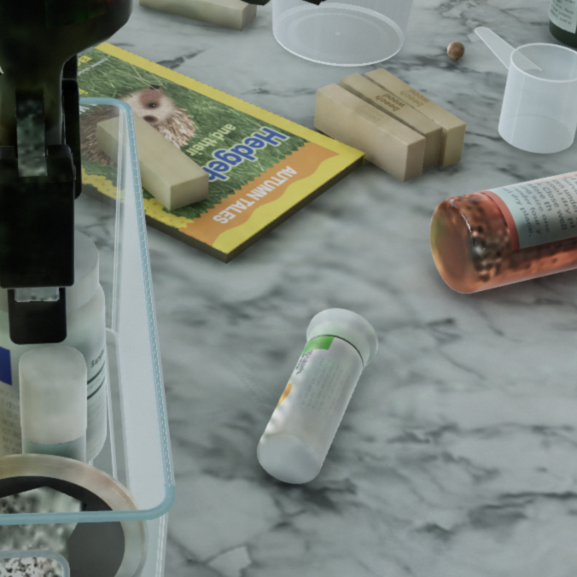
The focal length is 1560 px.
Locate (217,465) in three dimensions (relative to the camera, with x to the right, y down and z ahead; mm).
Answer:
(-31, 77, 680)

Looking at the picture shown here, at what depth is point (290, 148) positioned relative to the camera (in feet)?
2.896

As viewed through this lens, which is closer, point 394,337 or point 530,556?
point 530,556

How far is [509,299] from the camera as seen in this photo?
798mm

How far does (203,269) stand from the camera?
797 millimetres

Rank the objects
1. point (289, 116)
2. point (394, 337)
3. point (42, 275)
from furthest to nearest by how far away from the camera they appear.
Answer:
point (289, 116) → point (394, 337) → point (42, 275)

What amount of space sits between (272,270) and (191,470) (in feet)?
0.515

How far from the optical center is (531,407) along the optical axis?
73.0cm

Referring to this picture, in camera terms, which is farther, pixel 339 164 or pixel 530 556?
pixel 339 164

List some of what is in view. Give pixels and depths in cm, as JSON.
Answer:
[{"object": "red sauce bottle", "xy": [471, 234], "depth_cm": 76.7}, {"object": "white measuring scoop", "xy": [543, 71], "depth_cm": 93.3}]

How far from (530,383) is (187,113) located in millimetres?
279

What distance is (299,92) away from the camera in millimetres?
953

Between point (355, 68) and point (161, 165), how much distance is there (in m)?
0.204

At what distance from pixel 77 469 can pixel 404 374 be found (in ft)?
0.707

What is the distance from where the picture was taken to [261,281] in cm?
79.3

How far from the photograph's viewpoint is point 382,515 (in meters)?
0.664

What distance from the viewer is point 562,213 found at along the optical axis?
2.574ft

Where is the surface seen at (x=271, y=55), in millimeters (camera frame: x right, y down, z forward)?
(-11, -147, 988)
